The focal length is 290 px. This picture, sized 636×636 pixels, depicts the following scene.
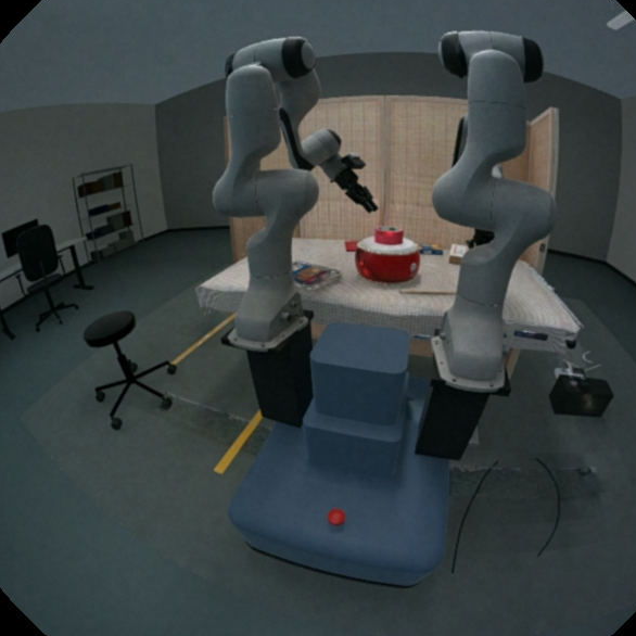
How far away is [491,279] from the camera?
488 millimetres

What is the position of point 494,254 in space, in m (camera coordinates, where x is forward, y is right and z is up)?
(0.464, 0.323, 0.117)

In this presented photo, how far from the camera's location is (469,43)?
0.319 m

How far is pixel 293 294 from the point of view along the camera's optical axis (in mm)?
724

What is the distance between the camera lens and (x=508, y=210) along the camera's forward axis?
413mm

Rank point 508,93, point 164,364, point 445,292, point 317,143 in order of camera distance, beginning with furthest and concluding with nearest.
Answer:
point 164,364, point 445,292, point 317,143, point 508,93

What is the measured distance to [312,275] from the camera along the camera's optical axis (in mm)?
1041

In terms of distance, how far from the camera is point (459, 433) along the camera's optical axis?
2.191 ft

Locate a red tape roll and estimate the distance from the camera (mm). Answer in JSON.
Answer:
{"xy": [384, 237], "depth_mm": 963}

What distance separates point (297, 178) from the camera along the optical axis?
0.573m

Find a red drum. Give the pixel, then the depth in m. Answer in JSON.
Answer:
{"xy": [404, 261], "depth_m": 0.937}

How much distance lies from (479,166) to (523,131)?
111 millimetres

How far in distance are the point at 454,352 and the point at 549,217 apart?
315 mm

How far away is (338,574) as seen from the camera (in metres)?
0.628

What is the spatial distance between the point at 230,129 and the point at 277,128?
9.8 centimetres

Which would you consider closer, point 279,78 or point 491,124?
point 491,124

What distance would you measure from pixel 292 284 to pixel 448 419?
52.2 cm

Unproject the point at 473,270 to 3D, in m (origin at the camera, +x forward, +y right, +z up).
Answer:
(0.505, 0.298, 0.091)

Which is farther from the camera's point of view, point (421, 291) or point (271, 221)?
point (421, 291)
